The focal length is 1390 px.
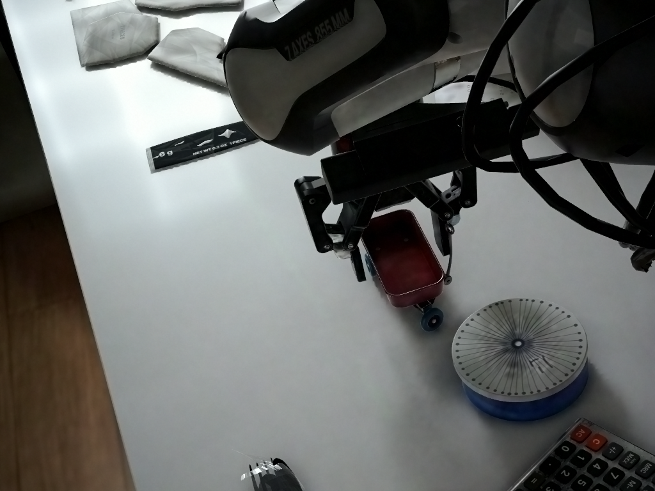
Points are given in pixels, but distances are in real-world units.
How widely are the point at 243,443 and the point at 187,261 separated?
22.6 centimetres

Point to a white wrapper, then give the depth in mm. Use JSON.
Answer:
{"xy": [107, 24], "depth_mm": 1545}

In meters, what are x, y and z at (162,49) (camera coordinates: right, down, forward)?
(-0.176, -0.210, 1.485)

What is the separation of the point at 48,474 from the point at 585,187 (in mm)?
1133

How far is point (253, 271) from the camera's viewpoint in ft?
3.983

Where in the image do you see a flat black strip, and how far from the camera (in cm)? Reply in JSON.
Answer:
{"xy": [203, 147], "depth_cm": 135.5}

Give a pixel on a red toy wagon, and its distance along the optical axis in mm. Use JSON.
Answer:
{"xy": [400, 264], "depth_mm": 1150}

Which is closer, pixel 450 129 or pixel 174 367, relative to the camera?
pixel 450 129

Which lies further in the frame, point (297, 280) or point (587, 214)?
point (297, 280)

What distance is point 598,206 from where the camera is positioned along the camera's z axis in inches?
47.16

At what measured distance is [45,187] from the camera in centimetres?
251.9

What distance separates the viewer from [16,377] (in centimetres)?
223.0

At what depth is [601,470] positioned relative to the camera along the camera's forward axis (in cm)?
97.3

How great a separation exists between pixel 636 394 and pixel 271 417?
280 millimetres

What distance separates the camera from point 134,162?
4.465 ft

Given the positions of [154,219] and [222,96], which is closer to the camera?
[154,219]

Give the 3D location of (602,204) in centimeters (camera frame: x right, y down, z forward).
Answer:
(23.7, -3.5, 119.8)

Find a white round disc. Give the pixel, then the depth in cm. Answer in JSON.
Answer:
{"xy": [529, 356], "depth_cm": 104.1}

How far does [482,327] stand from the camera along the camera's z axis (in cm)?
107.1

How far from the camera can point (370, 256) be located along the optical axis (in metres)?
1.138

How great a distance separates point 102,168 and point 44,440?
34.15 inches
